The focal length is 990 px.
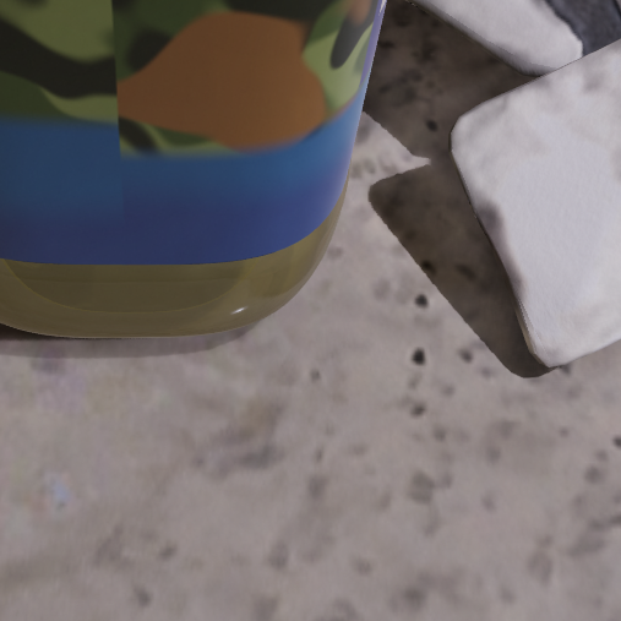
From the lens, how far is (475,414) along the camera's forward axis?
6.60 inches

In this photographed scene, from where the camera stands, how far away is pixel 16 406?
0.518 feet

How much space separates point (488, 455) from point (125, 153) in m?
0.080

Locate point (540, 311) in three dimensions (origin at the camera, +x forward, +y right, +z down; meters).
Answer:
(0.166, 0.038, 0.000)

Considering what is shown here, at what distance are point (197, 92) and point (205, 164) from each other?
0.47 inches

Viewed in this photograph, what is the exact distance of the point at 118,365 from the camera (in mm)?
164

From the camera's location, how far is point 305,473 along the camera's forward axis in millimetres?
158

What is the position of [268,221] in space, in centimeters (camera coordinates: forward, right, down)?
(13.6, -0.6, -1.2)

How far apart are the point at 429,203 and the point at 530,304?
0.116ft

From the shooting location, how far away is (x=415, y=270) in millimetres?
183

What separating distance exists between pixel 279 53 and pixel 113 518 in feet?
0.249

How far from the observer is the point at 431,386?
170 millimetres

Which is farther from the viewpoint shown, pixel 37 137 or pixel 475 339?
pixel 475 339

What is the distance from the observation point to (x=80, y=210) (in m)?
0.128

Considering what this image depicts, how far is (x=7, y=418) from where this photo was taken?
0.157 meters

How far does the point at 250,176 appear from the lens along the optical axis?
5.02 inches

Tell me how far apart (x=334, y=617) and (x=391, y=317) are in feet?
0.182

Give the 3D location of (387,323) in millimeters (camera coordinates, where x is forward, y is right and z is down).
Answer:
(176, 14, 2)

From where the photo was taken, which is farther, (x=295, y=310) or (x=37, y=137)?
(x=295, y=310)

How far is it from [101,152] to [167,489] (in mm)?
58
